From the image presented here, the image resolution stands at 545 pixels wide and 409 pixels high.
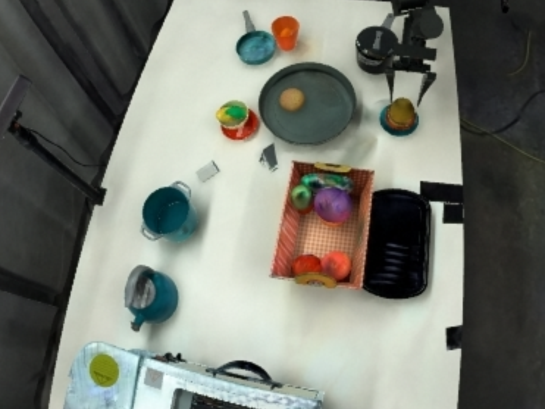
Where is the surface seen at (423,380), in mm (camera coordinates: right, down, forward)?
(305, 384, 824)

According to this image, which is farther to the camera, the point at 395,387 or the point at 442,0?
the point at 442,0

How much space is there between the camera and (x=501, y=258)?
1599 mm

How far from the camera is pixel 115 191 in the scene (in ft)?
3.508

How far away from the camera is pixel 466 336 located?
151.8cm

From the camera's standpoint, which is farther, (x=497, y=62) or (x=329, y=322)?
(x=497, y=62)

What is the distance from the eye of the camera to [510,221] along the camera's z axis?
1644mm

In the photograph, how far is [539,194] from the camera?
166.0cm

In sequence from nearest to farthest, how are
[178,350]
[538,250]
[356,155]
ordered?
[178,350]
[356,155]
[538,250]

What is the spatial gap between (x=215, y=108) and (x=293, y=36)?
0.287 m

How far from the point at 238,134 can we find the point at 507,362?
1.343 metres

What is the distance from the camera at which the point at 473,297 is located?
1.565 meters

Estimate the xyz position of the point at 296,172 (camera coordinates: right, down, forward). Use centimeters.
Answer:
(5.2, -6.9, 94.1)

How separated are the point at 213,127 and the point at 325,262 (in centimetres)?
47.4

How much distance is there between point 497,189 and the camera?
1.703 meters

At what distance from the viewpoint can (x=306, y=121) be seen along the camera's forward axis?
3.491 ft

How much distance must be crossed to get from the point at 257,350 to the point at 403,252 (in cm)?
38.3

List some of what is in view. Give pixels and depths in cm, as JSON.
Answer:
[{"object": "grey plate", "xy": [318, 125], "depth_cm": 105.5}, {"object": "teal pot", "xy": [174, 225], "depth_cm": 101.6}, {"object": "light blue toaster oven", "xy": [134, 395], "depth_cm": 69.3}, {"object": "round cookware", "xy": [376, 36], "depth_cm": 102.1}]
